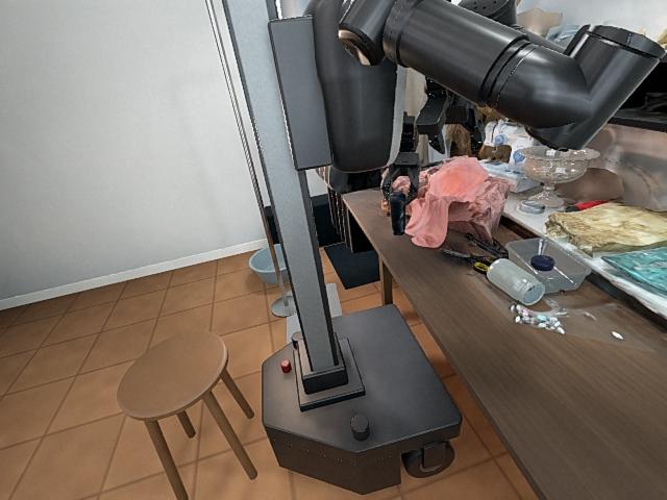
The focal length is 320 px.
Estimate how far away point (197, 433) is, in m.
1.330
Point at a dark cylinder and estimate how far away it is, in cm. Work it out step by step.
Pixel: (398, 198)
Endpoints: (397, 189), (397, 235)
Span in pixels = 235 - 189 = 46 px
True span ≈ 13.7 cm
Depth = focal length * true span / span in pixels = 320 * 13.7 / 46 = 95.3 cm
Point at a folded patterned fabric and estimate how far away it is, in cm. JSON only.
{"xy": [590, 228], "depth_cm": 78.9}
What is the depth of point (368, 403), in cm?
102.9
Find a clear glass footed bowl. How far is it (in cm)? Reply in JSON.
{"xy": [557, 165], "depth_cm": 91.6}
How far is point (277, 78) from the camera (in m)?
0.627
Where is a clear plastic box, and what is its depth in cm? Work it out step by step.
Pixel: (568, 263)
Endpoints: (520, 240), (576, 288)
Span in pixels = sqrt((576 - 520)^2 + (288 - 240)^2) = 74 px
True span ≈ 17.0 cm
Depth = focal length * true span / span in pixels = 320 * 17.0 / 74 = 73.5 cm
